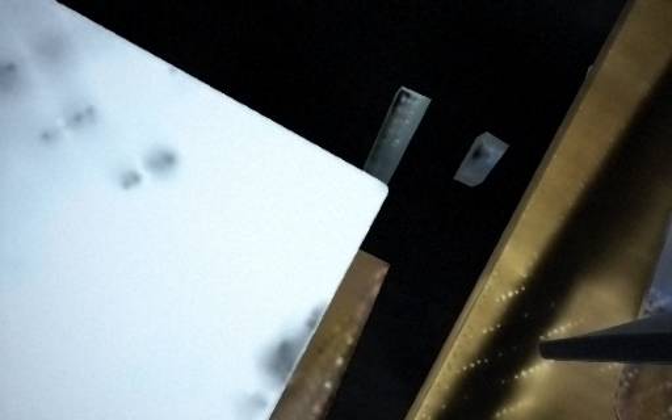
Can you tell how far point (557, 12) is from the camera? It's about 1467 mm away.
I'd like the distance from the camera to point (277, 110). The depth is 1384 mm.
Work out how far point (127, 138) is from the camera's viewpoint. Maybe 376 mm.
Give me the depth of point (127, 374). Around 371 mm.
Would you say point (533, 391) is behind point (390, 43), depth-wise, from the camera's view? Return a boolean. False
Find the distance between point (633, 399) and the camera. 619 mm, roughly.
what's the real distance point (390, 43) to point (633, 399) I'd say 911 mm.
